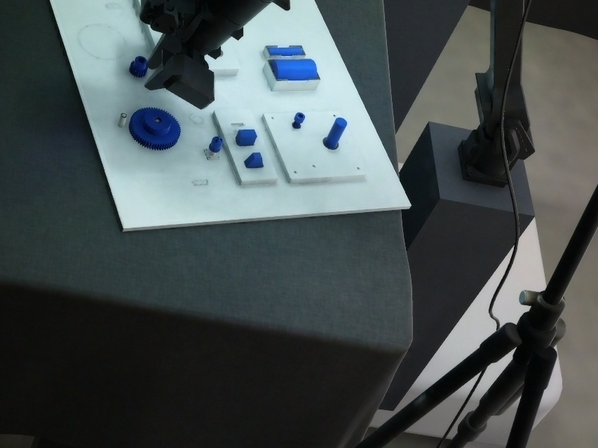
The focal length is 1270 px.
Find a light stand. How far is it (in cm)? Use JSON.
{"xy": [540, 361], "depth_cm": 134.6}
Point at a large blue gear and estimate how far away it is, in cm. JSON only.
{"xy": [162, 140], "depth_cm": 152.9}
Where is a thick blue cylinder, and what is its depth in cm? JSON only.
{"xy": [282, 66], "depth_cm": 165.5}
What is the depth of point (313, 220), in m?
1.56
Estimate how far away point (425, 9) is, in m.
2.07
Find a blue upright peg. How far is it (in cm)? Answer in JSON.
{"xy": [338, 131], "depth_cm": 160.4}
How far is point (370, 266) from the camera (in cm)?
154.2
